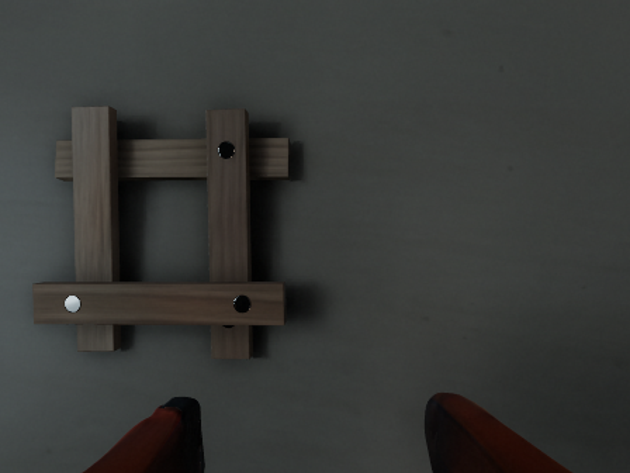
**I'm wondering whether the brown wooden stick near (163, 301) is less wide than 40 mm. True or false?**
true

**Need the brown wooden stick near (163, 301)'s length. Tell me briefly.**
Physically, the brown wooden stick near (163, 301) is about 109 mm in length.

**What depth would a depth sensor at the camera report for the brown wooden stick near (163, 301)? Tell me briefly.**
The brown wooden stick near (163, 301) has a depth from the camera of 180 mm.

